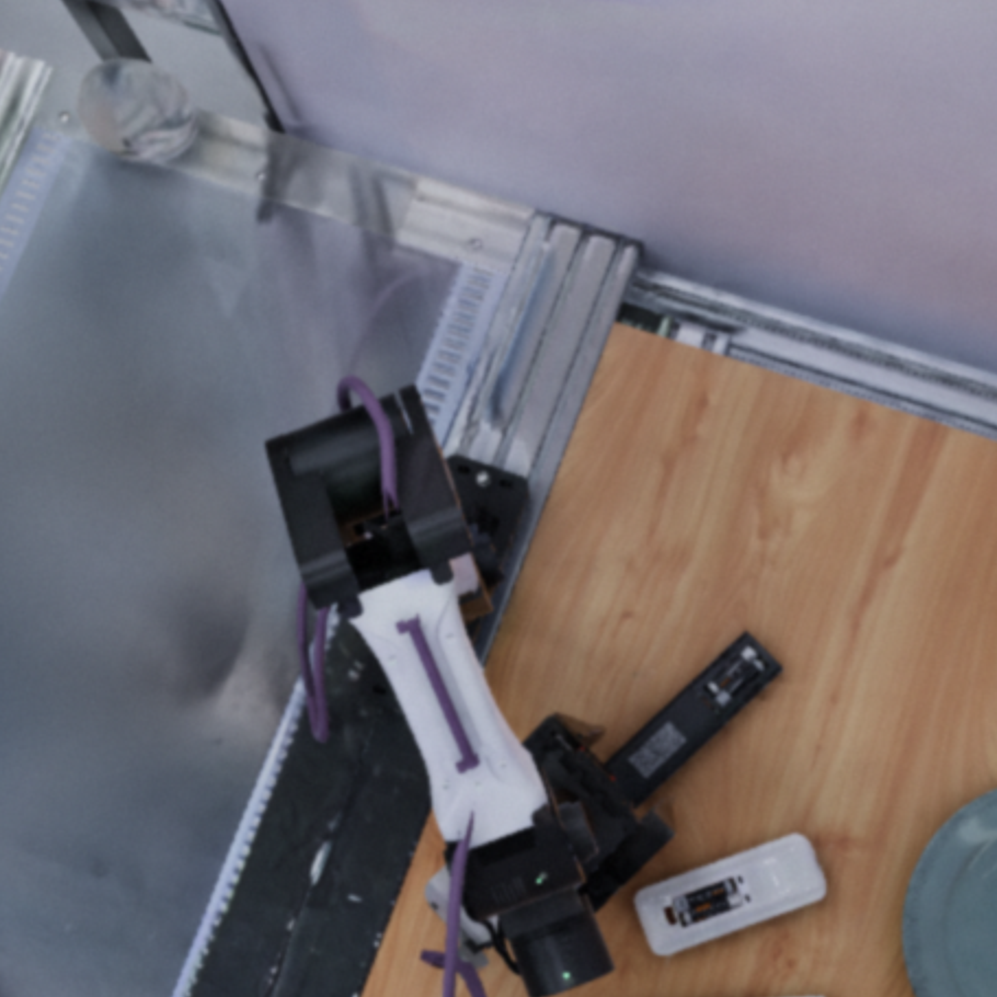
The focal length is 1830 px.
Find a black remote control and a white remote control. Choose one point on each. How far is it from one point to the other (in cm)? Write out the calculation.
Black remote control: pixel (704, 715), depth ≈ 133.9 cm
White remote control: pixel (754, 873), depth ≈ 129.9 cm
Offset across the image ≈ 11.0 cm
Depth offset = 133.9 − 129.9 = 4.0 cm
Distance = √(offset across the image² + depth offset²) = √(11.0² + 4.0²) = 11.7 cm
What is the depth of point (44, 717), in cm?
142.3
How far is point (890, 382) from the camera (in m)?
1.441
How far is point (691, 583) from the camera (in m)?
1.381
